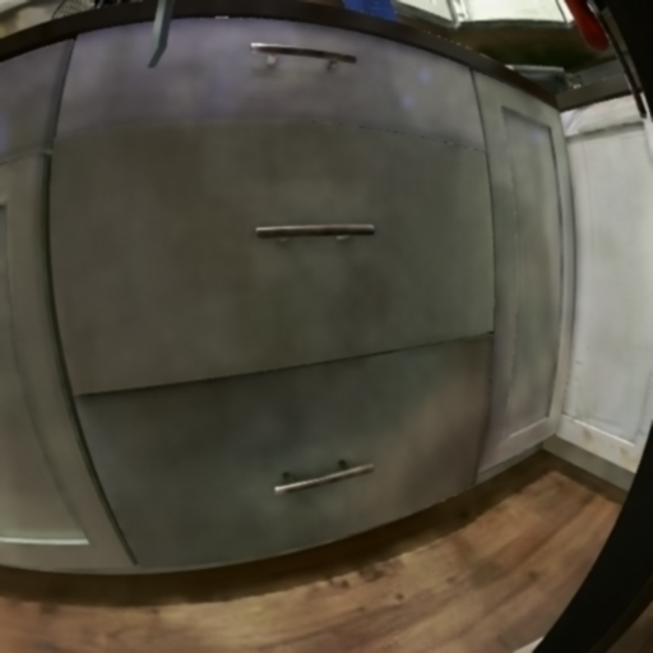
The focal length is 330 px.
Query: What distance is the cabinet door seen at x=542, y=378 from the camera at? (Unit: centimeters) Answer in a sentence.
Result: The depth is 58.2 centimeters.
Query: What's the front-to-back distance from point x=453, y=193 to point x=462, y=487, relative to the camera? (Unit: centimeters) Tell me briefly.
Result: Something like 9.9 centimeters.
Query: Give the depth of the drawer seen at x=202, y=499 relative to the camera. (Unit: centimeters) Tell me briefly.
Result: About 37.1 centimeters from the camera.
Query: In three-dimensional space, how far apart are point x=58, y=74 and the drawer seen at x=202, y=499? (Unit: centimeters) Tell me briefly.
Result: Looks like 58.2 centimeters.
